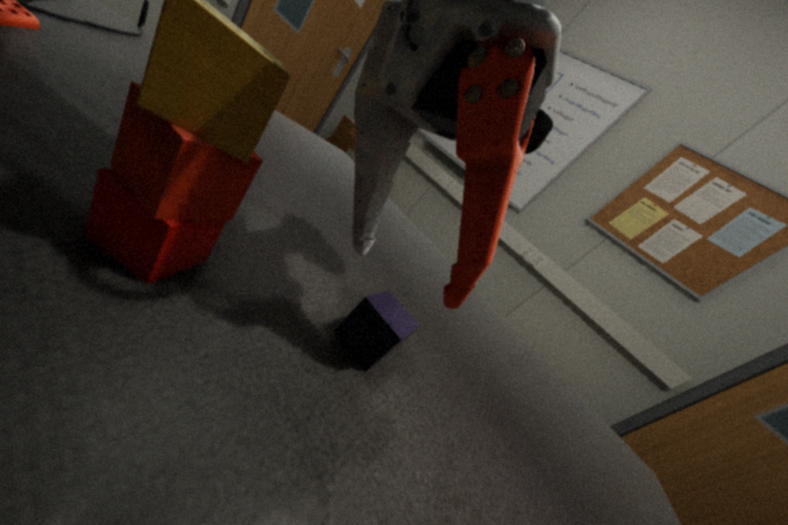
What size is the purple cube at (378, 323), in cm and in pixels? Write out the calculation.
Physical size: about 4.0 cm
Edge pixels: (348, 350), (401, 304)
Apparent size = sqrt((401 - 348)^2 + (350 - 304)^2) = 70 px
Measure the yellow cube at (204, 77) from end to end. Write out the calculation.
Physical size: about 3.1 cm
Edge pixels: (179, 127), (233, 24)
Apparent size = sqrt((233 - 179)^2 + (127 - 24)^2) = 116 px
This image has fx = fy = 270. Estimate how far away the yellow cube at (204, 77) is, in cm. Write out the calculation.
Depth = focal length * physical size / apparent size = 270 * 3.1 / 116 = 7.2 cm
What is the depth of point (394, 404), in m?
0.137
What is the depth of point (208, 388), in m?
0.089
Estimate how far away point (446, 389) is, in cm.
17.8
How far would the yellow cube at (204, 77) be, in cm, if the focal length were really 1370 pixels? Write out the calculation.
Depth = focal length * physical size / apparent size = 1370 * 3.1 / 116 = 36.6 cm
